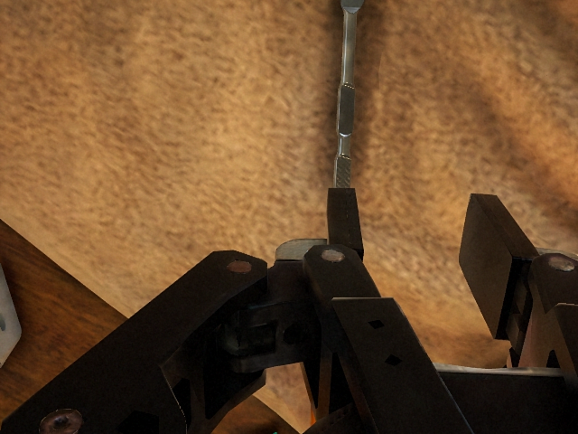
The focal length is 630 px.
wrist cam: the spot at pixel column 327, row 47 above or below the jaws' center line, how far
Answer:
up: 3.3 cm
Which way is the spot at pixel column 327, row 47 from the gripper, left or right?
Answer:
left
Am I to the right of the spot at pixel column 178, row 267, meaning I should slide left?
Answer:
yes
